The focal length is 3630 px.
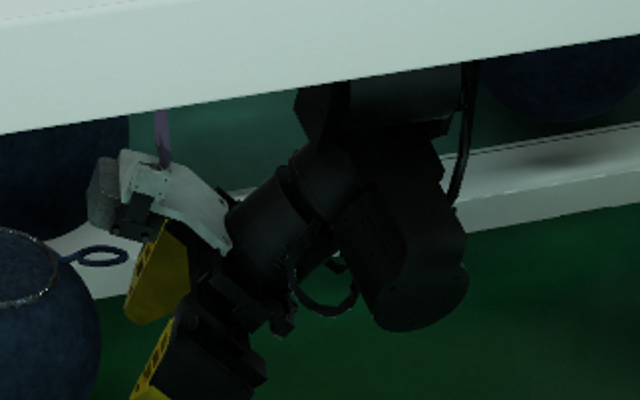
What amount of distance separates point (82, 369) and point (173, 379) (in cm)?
5.7

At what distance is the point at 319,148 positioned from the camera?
1972 mm

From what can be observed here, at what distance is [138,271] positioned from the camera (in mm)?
2119

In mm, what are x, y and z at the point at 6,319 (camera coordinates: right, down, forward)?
(-172, 66, 1997)

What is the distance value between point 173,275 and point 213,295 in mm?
102

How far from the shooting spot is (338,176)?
78.69 inches

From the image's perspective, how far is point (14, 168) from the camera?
2.118 m

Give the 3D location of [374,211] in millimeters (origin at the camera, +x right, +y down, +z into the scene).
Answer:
(30, 6, 1964)

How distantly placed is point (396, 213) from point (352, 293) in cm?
8.2

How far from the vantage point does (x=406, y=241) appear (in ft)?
6.342

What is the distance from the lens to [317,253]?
2022mm

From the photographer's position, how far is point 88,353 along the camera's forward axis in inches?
79.97

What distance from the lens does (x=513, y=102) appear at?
2.345 metres

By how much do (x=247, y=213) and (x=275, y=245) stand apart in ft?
0.083

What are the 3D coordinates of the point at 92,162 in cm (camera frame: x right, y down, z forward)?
(-13.4, -2.2, 213.7)

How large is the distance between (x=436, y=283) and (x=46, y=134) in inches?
11.18

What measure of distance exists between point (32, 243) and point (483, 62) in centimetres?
40.9

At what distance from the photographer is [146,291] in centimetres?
211.1
